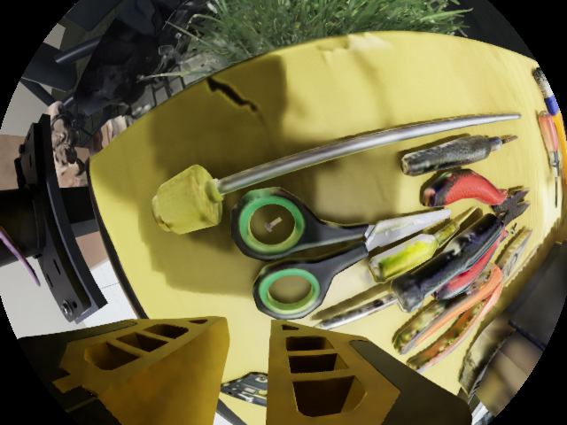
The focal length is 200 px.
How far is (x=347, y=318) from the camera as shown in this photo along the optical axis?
9.4 centimetres

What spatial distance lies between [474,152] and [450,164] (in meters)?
0.022

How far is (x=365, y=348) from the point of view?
0.120 feet

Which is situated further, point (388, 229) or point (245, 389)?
point (245, 389)

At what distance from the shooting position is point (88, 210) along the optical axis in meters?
0.146

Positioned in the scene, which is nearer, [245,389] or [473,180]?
[473,180]

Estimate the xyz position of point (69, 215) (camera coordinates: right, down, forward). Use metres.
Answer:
(-0.208, 0.003, 0.119)

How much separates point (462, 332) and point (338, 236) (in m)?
0.141

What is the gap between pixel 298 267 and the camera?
96mm

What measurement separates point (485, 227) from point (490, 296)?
0.070m

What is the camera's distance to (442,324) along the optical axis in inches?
3.64

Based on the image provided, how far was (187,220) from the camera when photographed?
0.248 ft

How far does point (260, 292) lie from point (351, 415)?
8.7cm

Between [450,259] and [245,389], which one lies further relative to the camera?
[245,389]

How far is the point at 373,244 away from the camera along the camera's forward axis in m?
0.096

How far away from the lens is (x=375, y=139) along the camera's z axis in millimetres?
80

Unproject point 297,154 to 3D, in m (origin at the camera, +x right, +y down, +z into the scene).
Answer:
(0.006, -0.024, 0.082)
